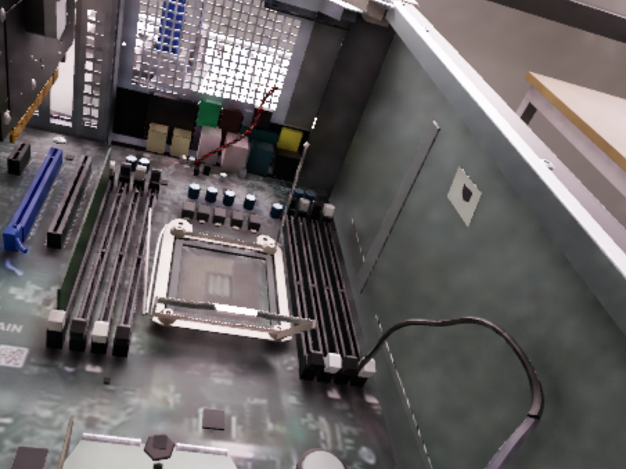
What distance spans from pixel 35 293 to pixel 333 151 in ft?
0.81

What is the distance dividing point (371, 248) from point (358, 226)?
0.04 metres

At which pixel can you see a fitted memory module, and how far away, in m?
(85, 227), 0.273 m

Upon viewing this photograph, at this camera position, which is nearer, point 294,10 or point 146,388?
point 146,388

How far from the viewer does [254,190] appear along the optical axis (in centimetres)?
40.9

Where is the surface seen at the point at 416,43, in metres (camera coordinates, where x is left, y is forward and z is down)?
(-0.055, 0.301, -0.103)

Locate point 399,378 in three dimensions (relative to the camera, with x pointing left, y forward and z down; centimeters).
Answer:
(-4.4, 27.2, 7.3)

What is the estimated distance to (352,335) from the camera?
304 millimetres

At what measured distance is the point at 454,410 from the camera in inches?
8.77

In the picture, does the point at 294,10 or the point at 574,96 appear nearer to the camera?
the point at 294,10

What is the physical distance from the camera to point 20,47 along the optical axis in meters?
0.23

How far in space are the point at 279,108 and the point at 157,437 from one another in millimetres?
322

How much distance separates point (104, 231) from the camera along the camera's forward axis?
0.998 feet

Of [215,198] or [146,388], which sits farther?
[215,198]

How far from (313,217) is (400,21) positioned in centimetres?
13.7

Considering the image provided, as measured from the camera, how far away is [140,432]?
22.1cm

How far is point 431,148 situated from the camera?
0.29m

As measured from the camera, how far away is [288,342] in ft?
0.96
